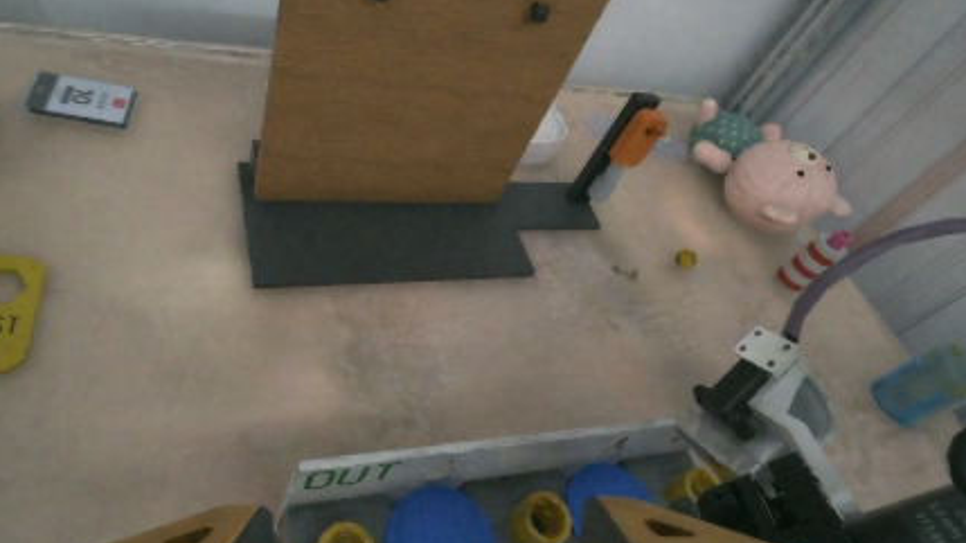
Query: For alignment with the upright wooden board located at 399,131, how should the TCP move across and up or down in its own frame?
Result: Left by 2.1 centimetres; down by 2.6 centimetres.
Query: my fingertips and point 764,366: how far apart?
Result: About 20.0 centimetres.
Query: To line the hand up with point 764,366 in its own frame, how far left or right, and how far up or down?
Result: Right by 13.1 centimetres; down by 5.8 centimetres.
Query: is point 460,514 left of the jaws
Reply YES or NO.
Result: NO.
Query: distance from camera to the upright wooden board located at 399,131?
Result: About 51.1 centimetres.
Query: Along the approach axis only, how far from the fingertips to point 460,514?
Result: About 20.8 centimetres.
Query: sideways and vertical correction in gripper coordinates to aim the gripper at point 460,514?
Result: Right by 2.0 centimetres; down by 19.9 centimetres.
